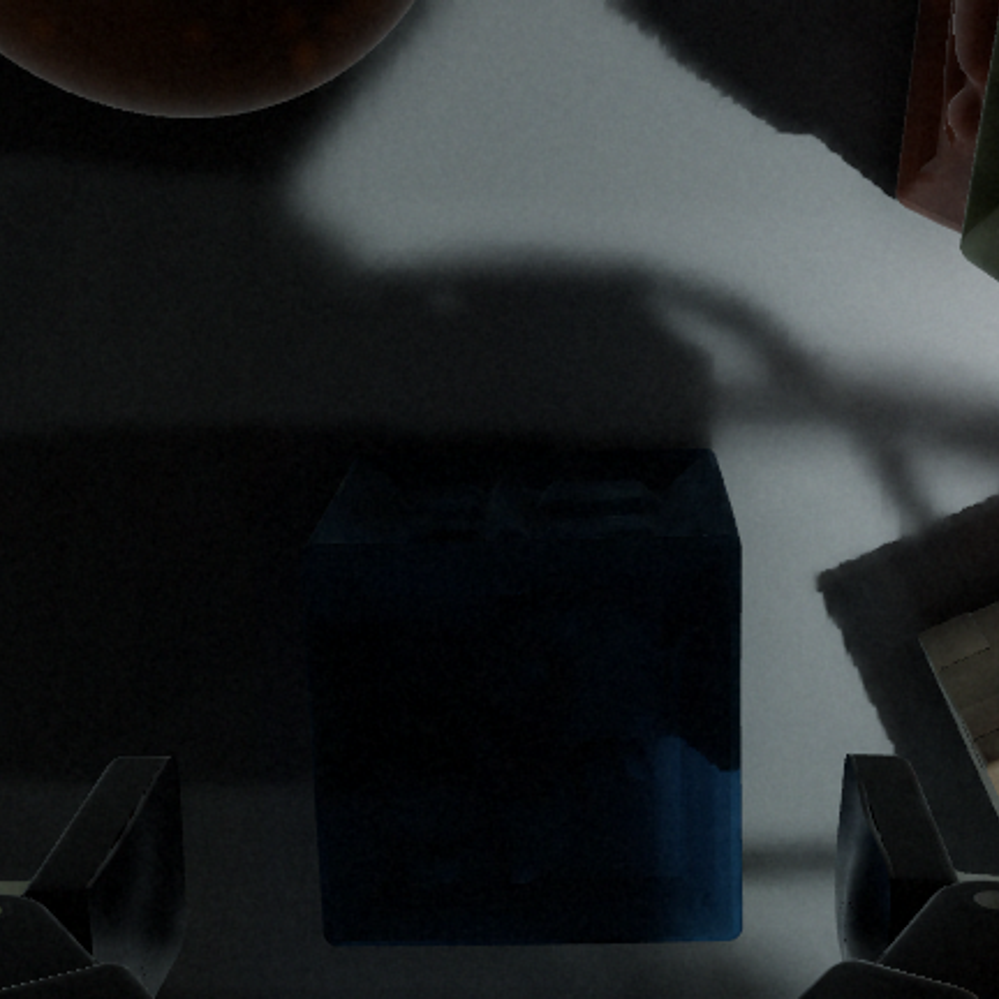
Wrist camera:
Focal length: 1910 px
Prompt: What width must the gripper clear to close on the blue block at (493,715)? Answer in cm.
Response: 5.3 cm

